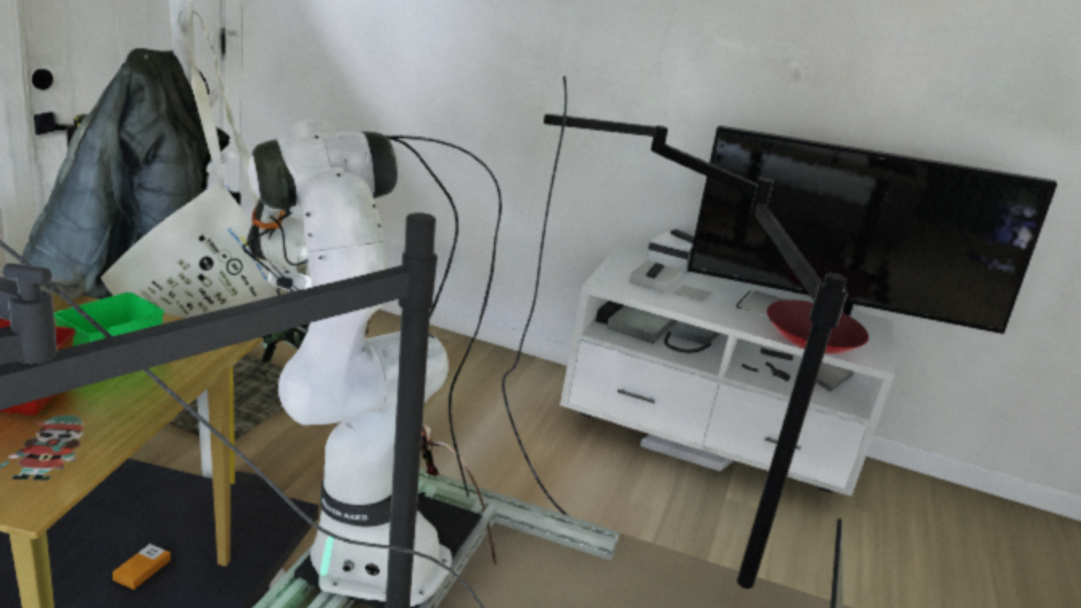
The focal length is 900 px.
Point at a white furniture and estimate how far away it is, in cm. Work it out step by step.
Location: (620, 383)
Edge pixels: (574, 371), (710, 412)
Span in the image = sqrt((710 - 574)**2 + (412 - 371)**2) = 142 px
Actual span ~ 50.2 cm
Depth = focal length * actual span / span in the image = 900 * 50.2 / 142 = 318.2 cm
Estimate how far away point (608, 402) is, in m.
3.204
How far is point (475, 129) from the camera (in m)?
3.510
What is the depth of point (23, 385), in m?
0.681
